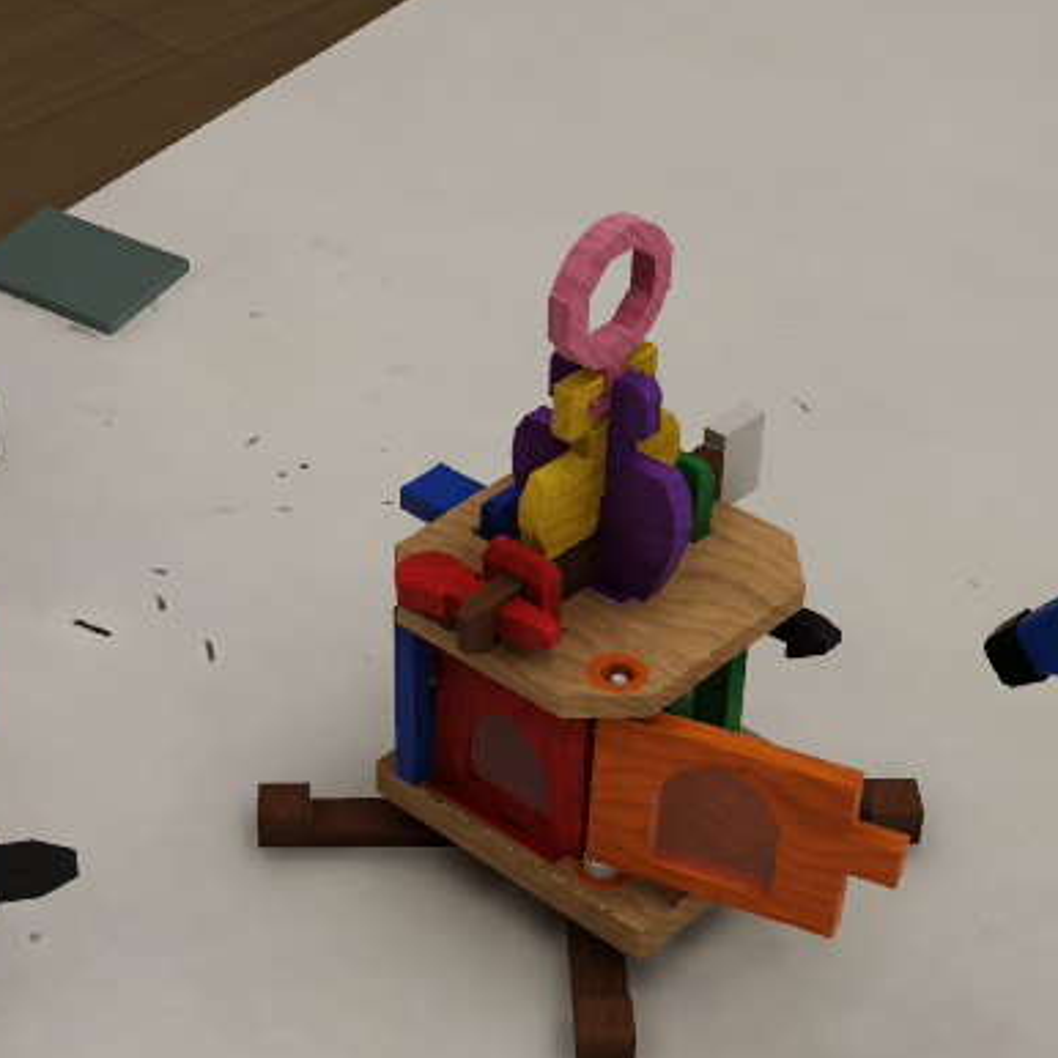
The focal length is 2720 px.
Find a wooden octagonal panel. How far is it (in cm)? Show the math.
Location: (659, 650)
Edges: (482, 671), (803, 569)
Span in pixels = √((803 − 482)² + (671 − 569)²) = 337 px
Actual span ≈ 8.7 cm
Distance = focal length × actual span / span in pixels = 2720 × 8.7 / 337 = 70.2 cm
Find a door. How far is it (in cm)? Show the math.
Location: (752, 859)
Edges: (592, 783), (903, 866)
Span in pixels = √((903 − 592)² + (866 − 783)²) = 322 px
Actual span ≈ 7.7 cm
Distance = focal length × actual span / span in pixels = 2720 × 7.7 / 322 = 65.0 cm
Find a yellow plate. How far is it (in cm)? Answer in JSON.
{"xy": [549, 491], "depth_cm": 64.3}
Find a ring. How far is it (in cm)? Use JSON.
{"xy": [609, 363], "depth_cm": 63.4}
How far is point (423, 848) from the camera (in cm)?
73.4
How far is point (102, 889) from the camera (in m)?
0.729
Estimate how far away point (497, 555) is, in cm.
65.5
